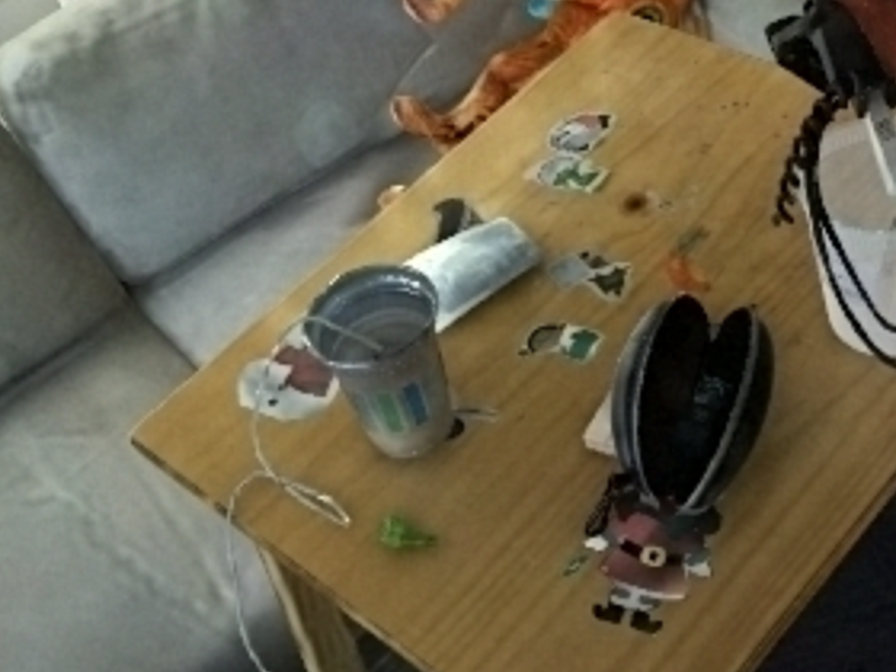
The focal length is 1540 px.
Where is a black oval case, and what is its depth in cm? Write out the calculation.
Location: (651, 414)
Edge pixels: (611, 409), (757, 437)
Size in the image = √((757 − 611)² + (437 − 409)²) = 149 px
Physical size ≈ 9.6 cm
Distance = focal length × physical size / size in the image = 1540 × 9.6 / 149 = 99.2 cm
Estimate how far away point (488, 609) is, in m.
1.003
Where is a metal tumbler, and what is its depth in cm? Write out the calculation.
Location: (392, 408)
Edge pixels: (363, 265), (389, 454)
Size in the image = √((389 − 363)² + (454 − 265)²) = 191 px
Physical size ≈ 13.8 cm
Distance = focal length × physical size / size in the image = 1540 × 13.8 / 191 = 111.3 cm
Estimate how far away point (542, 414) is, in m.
1.115
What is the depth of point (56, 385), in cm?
200.4
